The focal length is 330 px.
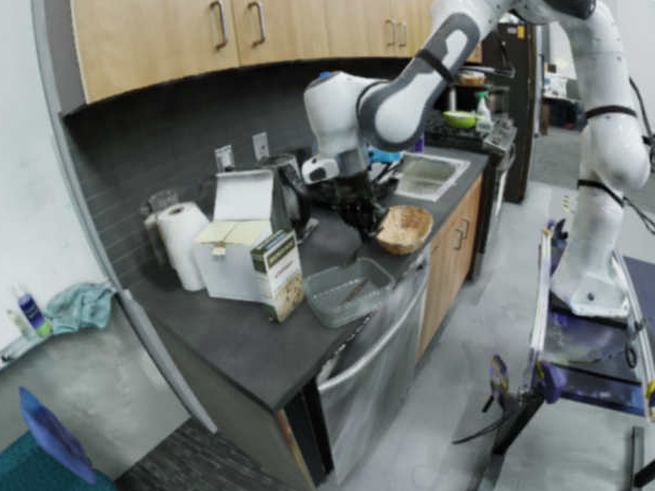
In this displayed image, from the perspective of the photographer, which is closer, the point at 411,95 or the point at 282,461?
the point at 411,95

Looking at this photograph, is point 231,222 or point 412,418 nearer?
point 231,222

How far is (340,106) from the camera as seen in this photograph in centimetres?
50.5

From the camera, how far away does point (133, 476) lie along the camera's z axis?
40.72 inches

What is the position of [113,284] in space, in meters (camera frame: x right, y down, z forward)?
(-0.710, 0.128, 0.925)

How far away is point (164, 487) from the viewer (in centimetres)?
101.2

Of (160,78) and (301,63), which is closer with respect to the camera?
(160,78)

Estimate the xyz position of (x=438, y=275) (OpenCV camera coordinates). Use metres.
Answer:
(0.444, 0.120, 1.260)

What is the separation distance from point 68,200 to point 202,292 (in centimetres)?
50.7

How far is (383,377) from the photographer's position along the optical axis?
93.9 cm

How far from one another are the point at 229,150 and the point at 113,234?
1.505 feet

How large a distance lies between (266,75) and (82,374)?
125.7 cm

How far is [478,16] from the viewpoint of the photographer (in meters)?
0.38

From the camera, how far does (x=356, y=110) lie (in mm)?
503

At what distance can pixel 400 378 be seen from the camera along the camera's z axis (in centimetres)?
113.1

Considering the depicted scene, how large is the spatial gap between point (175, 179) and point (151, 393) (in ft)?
2.95

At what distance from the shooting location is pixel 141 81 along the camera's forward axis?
46.7 cm
